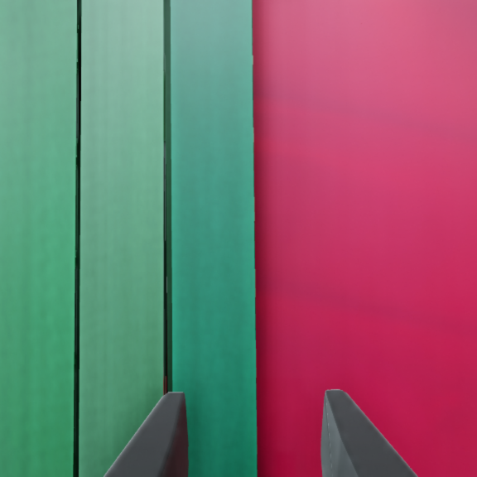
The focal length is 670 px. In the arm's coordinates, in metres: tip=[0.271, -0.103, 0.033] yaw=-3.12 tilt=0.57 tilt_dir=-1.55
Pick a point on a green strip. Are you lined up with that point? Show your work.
Green strip: at (16, 361)
Going straight down, the gripper lands at: (253, 399)
Error right in the picture ≈ -0.044 m
Error up in the picture ≈ 0.008 m
Picture right, in the arm's axes = (cos(yaw), sin(yaw)) = (cos(-3.12), sin(-3.12)) = (-1.000, -0.022)
Picture up, in the arm's axes = (-sin(yaw), cos(yaw)) = (0.022, -1.000)
Move = error right * picture right + error up * picture up = -0.044 * (-1.000, -0.022) + 0.008 * (0.022, -1.000) = (0.044, -0.007) m
Goal = tip + move = (0.271, -0.103) + (0.044, -0.007) = (0.315, -0.110) m
Distance to move = sqrt(0.044^2 + (-0.007)^2) = 0.045 m
Lined up (within 0.02 m)? 0.045 >= 0.02, so no
